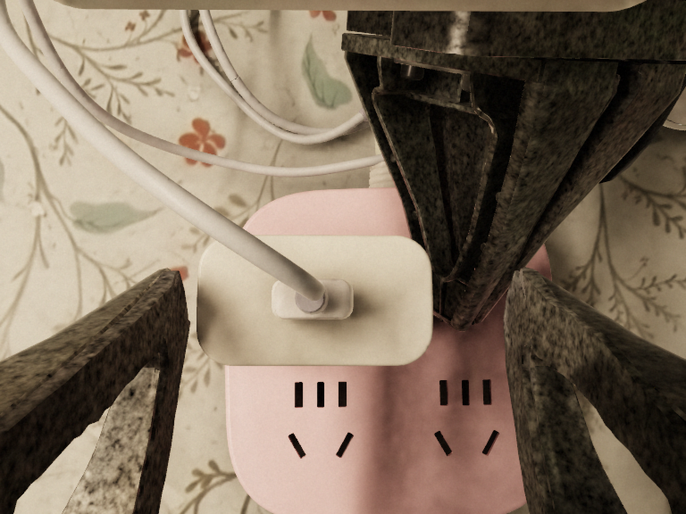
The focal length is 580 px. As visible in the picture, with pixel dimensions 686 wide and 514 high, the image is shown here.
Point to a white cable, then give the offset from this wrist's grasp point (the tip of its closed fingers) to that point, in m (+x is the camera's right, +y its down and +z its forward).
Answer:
(77, 103), offset (-0.039, -0.029, -0.031)

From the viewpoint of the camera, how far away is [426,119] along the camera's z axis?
0.156m

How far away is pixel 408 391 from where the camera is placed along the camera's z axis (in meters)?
0.169

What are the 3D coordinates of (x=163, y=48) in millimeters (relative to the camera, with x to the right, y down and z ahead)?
(-66, -76, 212)

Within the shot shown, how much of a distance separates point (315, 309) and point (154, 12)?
172 millimetres

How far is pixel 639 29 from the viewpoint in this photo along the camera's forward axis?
107mm

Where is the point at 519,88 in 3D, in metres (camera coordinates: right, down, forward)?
(0.037, -0.035, 0.122)

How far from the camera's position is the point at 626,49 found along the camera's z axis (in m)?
0.107

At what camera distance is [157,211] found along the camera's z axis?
205 mm

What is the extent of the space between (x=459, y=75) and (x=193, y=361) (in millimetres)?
128

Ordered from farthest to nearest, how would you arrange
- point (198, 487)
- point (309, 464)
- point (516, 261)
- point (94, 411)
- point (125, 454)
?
point (198, 487) → point (309, 464) → point (516, 261) → point (125, 454) → point (94, 411)

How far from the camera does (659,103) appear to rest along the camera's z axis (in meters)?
0.124

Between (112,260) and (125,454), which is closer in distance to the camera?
(125,454)

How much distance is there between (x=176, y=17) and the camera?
8.39 inches

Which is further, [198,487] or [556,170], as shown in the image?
[198,487]

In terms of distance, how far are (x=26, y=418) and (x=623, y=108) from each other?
0.117 metres

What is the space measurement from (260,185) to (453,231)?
0.077m

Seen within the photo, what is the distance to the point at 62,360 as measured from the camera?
0.237 ft
